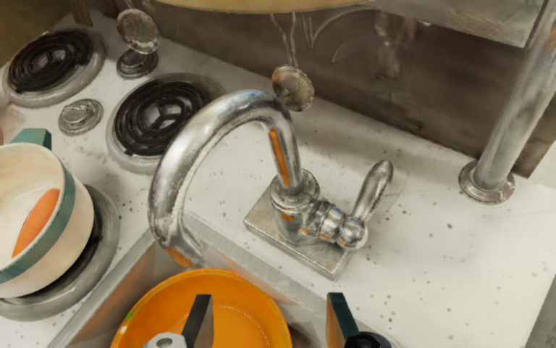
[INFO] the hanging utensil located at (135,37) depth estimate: 43 cm
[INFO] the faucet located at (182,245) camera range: 21 cm
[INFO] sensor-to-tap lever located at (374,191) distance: 31 cm
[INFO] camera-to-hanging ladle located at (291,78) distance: 33 cm
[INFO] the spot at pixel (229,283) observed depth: 39 cm
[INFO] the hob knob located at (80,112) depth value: 46 cm
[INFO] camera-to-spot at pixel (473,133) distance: 35 cm
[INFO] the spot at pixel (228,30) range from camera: 44 cm
